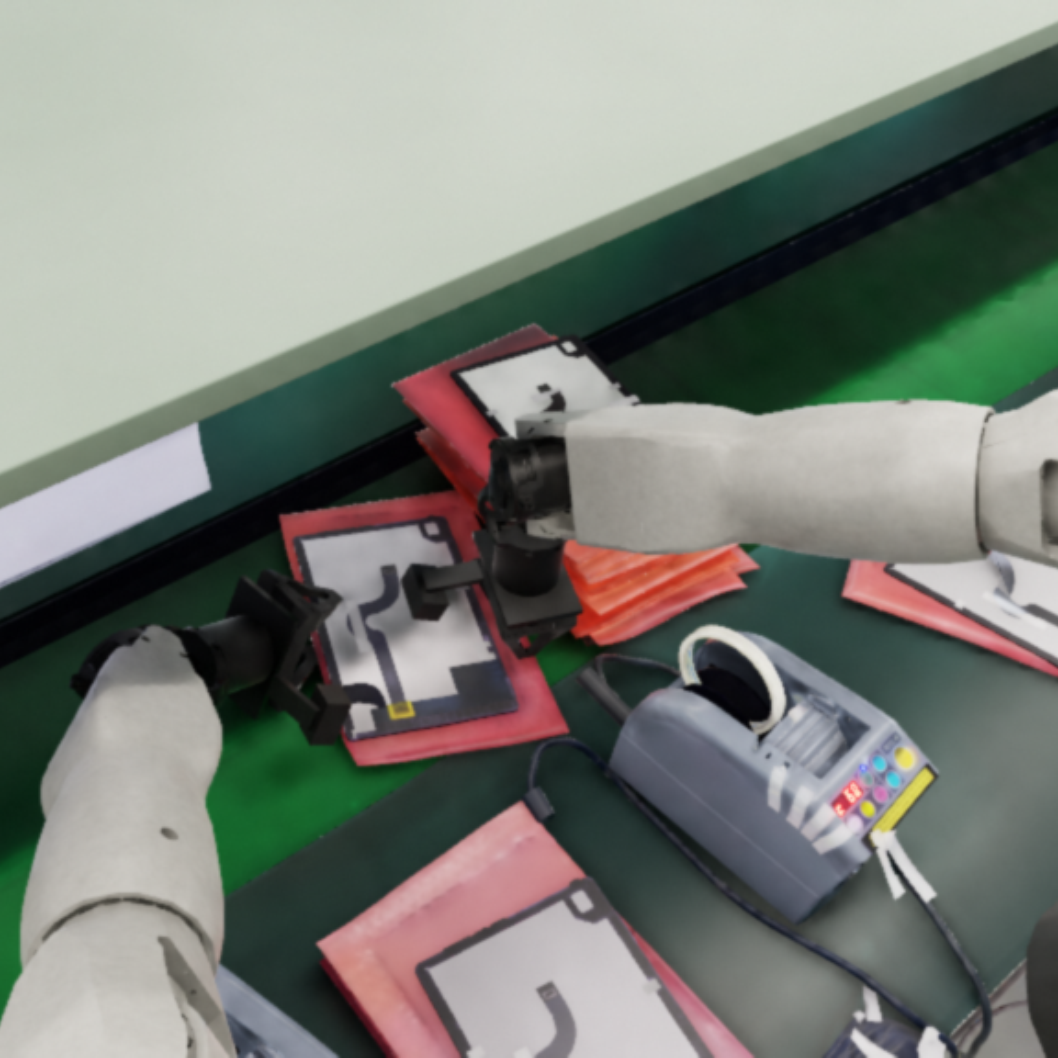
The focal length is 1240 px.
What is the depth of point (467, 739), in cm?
104.6
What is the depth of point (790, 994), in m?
0.918
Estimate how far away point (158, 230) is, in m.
0.665
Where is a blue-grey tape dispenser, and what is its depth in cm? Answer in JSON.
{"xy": [838, 785], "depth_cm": 87.9}
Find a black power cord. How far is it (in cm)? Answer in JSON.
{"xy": [539, 812], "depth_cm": 96.4}
